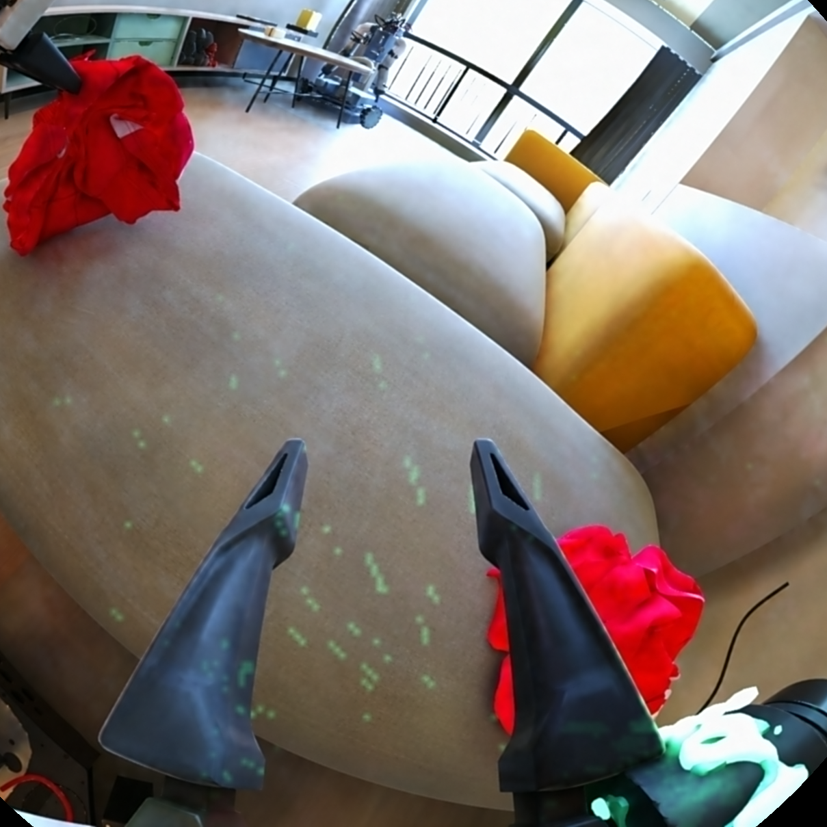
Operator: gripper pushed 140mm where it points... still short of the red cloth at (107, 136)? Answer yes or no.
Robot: yes
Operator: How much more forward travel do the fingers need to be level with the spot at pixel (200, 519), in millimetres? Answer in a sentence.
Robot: The approach-axis offset between the TCP and the spot at pixel (200, 519) is 59mm.
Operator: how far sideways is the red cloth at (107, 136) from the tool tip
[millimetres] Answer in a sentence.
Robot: The TCP must translate sideways to align with the red cloth at (107, 136), by 240mm to the left.
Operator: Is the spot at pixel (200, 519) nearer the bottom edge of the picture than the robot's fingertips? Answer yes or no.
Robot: Yes.
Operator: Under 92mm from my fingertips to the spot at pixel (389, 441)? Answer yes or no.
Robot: no
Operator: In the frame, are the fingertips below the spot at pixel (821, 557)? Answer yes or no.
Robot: No.
